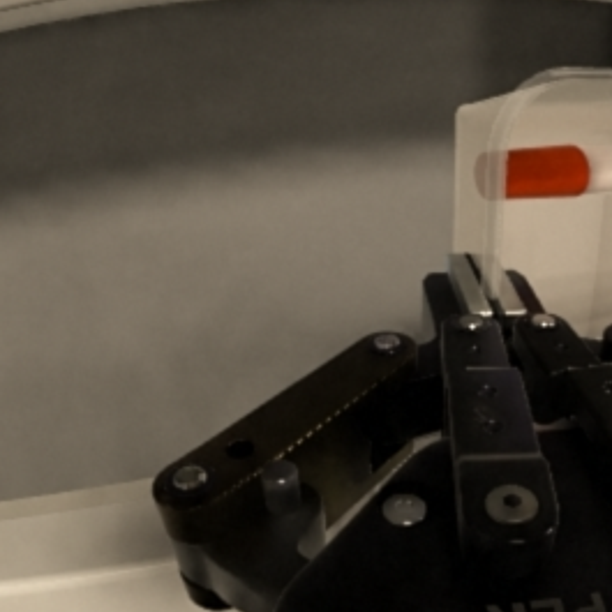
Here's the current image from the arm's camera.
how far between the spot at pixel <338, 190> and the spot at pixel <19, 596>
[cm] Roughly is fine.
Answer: 27 cm
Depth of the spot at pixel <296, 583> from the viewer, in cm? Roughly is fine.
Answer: 7 cm
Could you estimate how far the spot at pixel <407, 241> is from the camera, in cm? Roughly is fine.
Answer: 38 cm
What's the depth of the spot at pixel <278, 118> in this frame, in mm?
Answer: 333 mm
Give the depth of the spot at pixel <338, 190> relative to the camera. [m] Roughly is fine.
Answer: 0.36 m
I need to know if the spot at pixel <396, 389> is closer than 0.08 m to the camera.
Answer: no
